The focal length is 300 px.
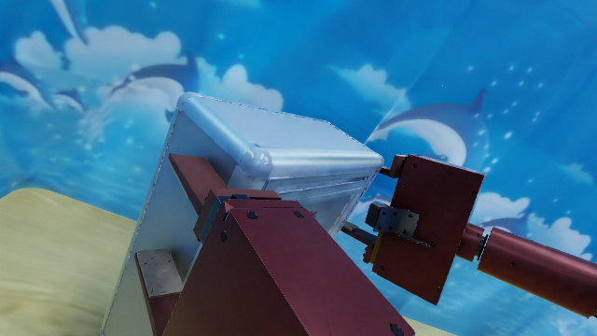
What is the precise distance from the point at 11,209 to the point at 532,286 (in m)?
0.611

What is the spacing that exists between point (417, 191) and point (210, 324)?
0.847 feet

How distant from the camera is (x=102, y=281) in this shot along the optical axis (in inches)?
14.96

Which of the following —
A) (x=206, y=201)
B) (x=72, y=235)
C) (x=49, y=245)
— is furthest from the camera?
(x=72, y=235)

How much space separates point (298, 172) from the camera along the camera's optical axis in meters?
0.210

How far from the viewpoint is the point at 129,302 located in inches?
10.73

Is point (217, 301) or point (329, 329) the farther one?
point (217, 301)

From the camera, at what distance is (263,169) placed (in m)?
0.178

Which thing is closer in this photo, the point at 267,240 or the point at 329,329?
the point at 329,329

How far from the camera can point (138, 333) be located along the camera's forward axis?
26.3cm

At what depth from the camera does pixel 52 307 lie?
0.329 m

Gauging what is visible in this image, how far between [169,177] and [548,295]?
0.330 metres

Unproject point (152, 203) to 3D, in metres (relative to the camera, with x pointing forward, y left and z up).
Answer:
(0.245, 0.119, -0.029)

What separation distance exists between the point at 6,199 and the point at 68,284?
0.565ft

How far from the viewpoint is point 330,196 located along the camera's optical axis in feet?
0.920

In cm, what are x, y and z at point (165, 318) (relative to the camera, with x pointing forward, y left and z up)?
(18.3, 8.1, -9.2)

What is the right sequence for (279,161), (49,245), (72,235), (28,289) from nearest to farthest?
(279,161), (28,289), (49,245), (72,235)

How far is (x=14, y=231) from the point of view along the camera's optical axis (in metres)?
0.382

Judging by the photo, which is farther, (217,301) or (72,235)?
(72,235)

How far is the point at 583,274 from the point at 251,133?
11.41 inches

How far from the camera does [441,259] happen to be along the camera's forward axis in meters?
0.305

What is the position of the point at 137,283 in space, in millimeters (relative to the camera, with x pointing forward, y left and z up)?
(262, 140, -100)
